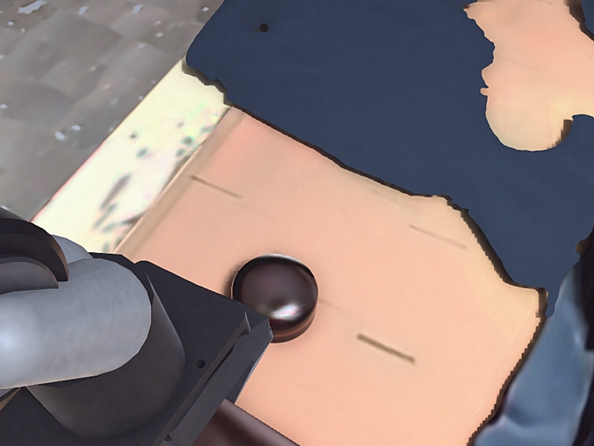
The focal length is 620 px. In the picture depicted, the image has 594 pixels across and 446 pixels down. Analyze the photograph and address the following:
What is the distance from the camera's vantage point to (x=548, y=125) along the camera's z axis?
50.5cm

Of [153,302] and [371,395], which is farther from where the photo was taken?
[371,395]

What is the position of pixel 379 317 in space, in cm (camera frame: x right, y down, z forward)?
(5.2, 6.0, 39.8)

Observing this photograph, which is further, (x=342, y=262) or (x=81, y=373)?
(x=342, y=262)

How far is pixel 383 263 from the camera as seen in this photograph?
16.58 inches

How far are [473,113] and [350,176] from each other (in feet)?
0.379

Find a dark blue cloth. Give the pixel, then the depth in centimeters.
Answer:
(402, 104), 49.0 centimeters

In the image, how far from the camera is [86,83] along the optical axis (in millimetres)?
1793

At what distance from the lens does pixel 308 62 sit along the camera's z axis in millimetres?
505

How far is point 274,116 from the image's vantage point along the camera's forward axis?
1.584 ft

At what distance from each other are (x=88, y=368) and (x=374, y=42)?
0.410 meters

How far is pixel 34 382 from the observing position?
160mm

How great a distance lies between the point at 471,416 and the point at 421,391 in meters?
0.031

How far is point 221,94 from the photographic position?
51.0 cm

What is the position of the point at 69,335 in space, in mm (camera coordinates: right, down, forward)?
(-60, 30, 164)

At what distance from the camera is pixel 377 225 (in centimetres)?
43.9

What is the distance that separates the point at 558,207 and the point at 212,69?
28.2cm

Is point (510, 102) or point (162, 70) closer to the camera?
point (510, 102)
